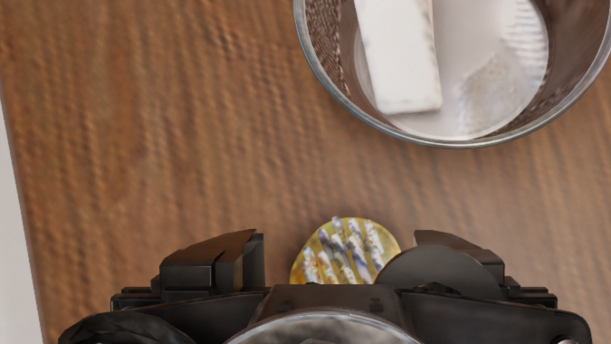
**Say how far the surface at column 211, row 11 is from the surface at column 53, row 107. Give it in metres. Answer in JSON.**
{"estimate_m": 0.084}

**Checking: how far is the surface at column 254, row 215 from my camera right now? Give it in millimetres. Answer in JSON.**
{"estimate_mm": 272}

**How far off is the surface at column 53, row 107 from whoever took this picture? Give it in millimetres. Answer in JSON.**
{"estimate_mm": 300}

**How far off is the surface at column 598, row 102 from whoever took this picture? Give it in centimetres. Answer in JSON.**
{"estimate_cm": 25.3}

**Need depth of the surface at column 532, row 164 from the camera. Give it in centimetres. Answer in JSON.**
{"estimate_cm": 25.4}

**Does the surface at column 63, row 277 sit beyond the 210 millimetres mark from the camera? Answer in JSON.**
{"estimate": true}

